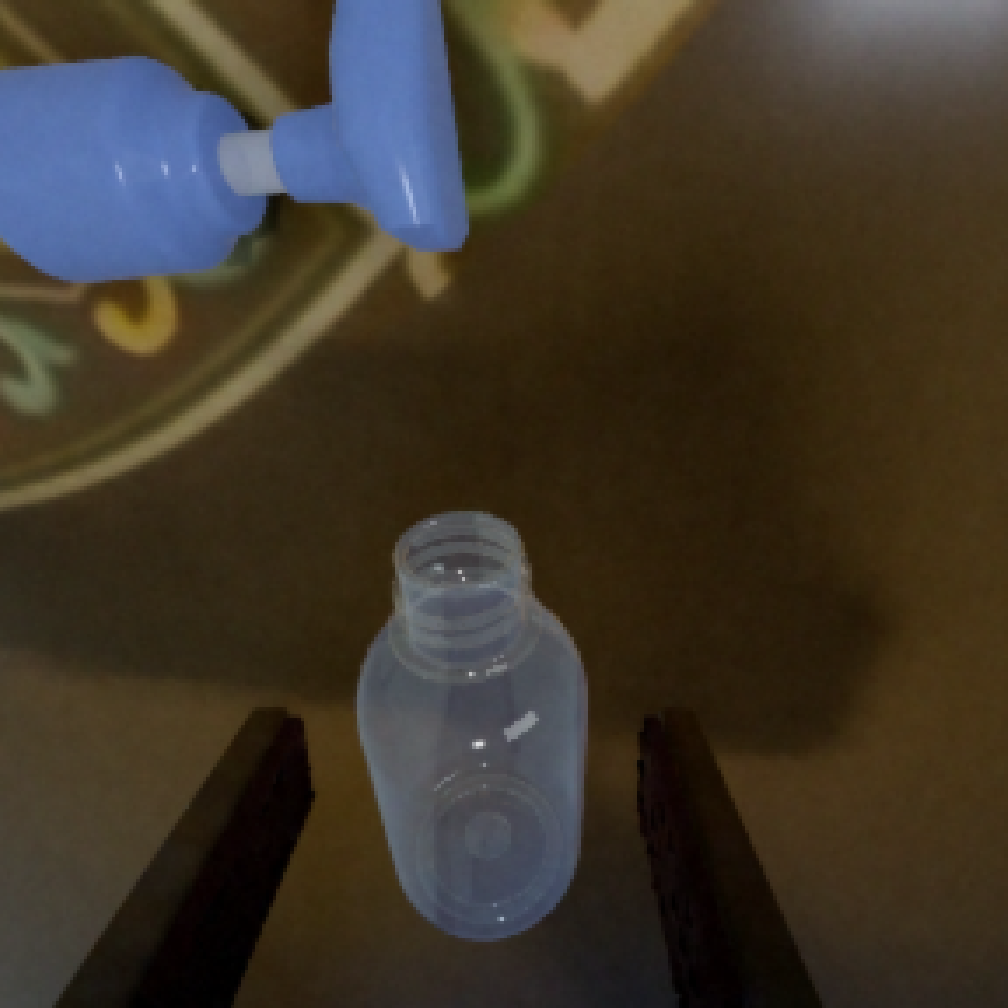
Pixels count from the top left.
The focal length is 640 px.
Input: What's the z-distance of the clear small bottle @ (453, 757) from the camera?
(A) 3 inches (B) 5 inches (C) 7 inches (D) 2 inches
Output: A
Input: Test: the clear small bottle @ (453, 757) width greater than 0.6 inches?
(A) No (B) Yes
Output: B
